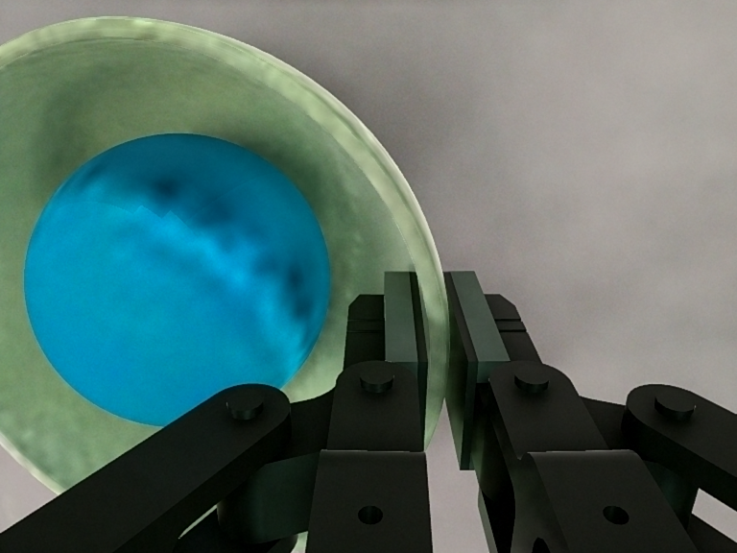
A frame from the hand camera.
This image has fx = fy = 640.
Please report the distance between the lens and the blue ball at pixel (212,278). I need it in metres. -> Depth: 0.115 meters.
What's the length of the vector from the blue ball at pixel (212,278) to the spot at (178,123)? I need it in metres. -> 0.055 meters
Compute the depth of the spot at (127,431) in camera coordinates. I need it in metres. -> I'd say 0.171 meters.
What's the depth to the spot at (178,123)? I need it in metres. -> The depth is 0.152 meters.
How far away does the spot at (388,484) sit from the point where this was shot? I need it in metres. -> Maybe 0.068 meters.
